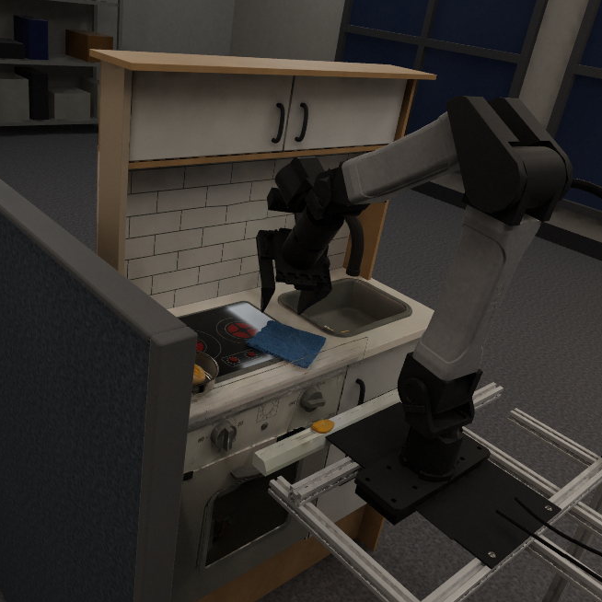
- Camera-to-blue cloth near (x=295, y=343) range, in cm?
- 106.2 cm
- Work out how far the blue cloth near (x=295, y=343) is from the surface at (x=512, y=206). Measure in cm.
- 51.1 cm
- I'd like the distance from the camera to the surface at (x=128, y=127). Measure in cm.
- 83.6 cm
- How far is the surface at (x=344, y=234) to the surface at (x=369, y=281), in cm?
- 11.5 cm
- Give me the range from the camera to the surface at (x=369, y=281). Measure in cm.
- 138.4 cm
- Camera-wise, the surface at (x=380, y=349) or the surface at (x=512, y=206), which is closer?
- the surface at (x=512, y=206)
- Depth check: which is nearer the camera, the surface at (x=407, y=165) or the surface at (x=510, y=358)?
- the surface at (x=407, y=165)
